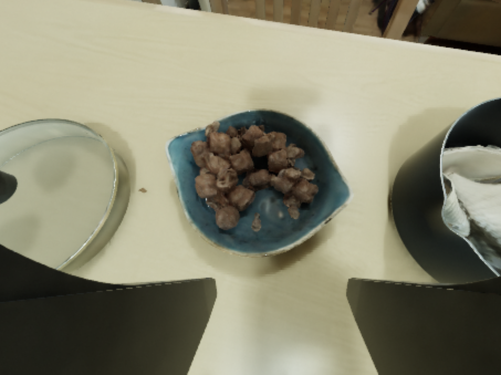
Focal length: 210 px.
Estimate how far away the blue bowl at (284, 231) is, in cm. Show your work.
Physical size ~ 18.3 cm
Edge pixels: (183, 213), (330, 152)
Size in the image = sqrt((330 - 183)**2 + (213 - 152)**2) = 159 px
Depth = focal length * physical size / size in the image = 210 * 18.3 / 159 = 24.2 cm
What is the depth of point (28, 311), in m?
0.030
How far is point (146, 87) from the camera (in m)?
0.324
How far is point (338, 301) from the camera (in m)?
0.230
